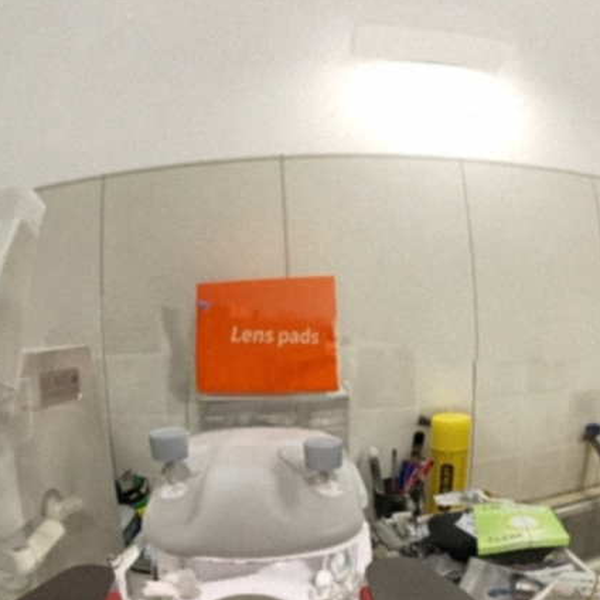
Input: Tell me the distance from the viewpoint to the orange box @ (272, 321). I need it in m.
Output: 0.544
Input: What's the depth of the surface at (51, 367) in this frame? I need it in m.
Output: 0.307
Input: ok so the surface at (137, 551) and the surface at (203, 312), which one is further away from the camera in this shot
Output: surface at (203, 312)
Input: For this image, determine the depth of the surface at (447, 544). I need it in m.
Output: 0.339
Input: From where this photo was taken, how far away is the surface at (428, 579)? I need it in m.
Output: 0.127
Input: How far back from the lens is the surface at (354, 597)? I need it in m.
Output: 0.246
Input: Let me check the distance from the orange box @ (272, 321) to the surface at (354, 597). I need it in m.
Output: 0.360
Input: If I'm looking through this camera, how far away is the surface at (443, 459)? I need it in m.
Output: 0.560
